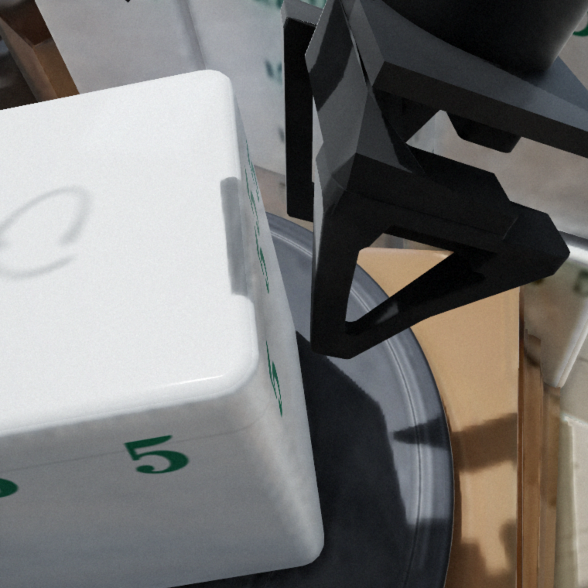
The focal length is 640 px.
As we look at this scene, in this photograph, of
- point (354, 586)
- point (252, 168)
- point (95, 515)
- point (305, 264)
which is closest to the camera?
point (95, 515)

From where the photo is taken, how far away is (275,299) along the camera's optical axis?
0.26m

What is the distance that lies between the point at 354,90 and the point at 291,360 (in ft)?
0.53

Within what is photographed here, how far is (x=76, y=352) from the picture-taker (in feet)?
0.57

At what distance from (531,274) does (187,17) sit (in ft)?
1.04

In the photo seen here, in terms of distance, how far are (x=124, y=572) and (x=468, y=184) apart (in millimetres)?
219

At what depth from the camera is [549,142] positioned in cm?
14.4

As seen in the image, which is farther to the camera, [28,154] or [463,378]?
[463,378]

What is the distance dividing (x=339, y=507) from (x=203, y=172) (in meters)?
0.19

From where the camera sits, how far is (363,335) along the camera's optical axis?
20.1 centimetres

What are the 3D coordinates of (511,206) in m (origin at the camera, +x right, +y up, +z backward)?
(0.052, 0.021, -0.155)

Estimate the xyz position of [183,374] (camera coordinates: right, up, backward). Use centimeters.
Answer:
(-2.8, -2.1, -16.5)

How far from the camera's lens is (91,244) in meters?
0.20

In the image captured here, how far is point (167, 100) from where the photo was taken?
0.24m

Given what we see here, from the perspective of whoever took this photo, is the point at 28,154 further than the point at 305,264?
No

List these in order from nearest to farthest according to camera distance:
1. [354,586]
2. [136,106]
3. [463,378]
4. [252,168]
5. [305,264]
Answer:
[136,106] → [252,168] → [354,586] → [463,378] → [305,264]

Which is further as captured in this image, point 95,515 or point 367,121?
point 95,515

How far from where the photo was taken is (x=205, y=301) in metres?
0.18

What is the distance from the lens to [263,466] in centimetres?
20.1

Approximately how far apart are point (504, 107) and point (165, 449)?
12.4 centimetres

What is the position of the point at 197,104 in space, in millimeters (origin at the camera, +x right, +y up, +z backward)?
(-35, 68, -232)

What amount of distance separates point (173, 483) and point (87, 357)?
0.178ft

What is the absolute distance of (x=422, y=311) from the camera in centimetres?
19.0
